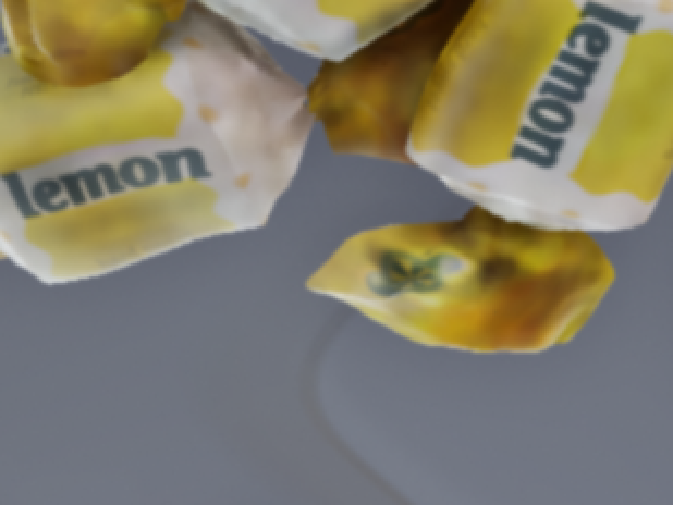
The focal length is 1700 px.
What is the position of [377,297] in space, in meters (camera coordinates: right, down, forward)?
(0.003, 0.003, 0.124)

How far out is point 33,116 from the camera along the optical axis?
0.108 meters

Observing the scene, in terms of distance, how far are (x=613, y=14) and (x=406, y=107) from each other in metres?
0.016

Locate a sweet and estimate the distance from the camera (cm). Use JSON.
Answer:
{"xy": [586, 38], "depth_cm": 10.3}

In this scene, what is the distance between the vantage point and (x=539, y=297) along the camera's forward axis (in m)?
0.124

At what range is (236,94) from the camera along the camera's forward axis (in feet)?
0.353

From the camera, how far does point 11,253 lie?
116 millimetres

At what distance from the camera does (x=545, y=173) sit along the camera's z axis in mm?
110

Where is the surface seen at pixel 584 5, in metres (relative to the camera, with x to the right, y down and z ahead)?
(0.015, -0.015, 0.102)

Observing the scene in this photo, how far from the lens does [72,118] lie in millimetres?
107

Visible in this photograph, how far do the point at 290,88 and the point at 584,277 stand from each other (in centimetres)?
2.9

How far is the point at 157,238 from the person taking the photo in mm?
115

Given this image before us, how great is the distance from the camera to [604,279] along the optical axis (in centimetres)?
12.6
